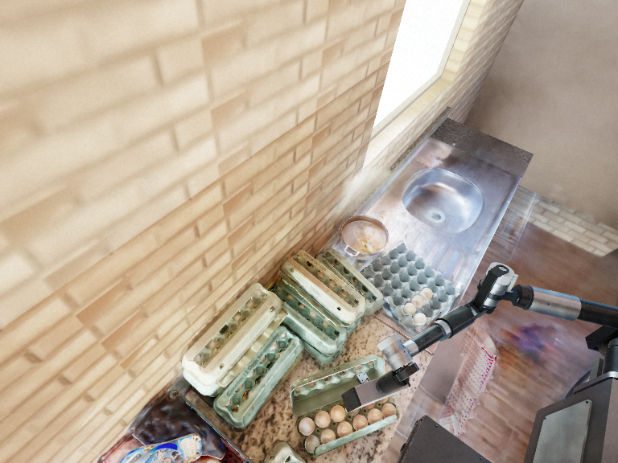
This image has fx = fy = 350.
Measured in 3D, the distance from the gray egg tray located at column 389, row 269 to the beige egg carton located at column 328, row 301 is 0.39 metres.
The beige egg carton located at column 328, row 301 has a depth from the camera of 1.07 metres.
The segment joining the point at column 463, row 342 and the point at column 386, row 215 has a length of 1.20 metres.
The gray egg tray located at column 389, row 269 sits 1.37 metres from the camera.
Taking the point at column 113, row 298 as the reference, the point at column 191, row 246 is farther away by 0.11 metres.
The estimated depth of the point at column 386, row 215 from the camera is 1.62 metres.
The camera is separated from the point at column 463, row 342 by 2.27 metres.
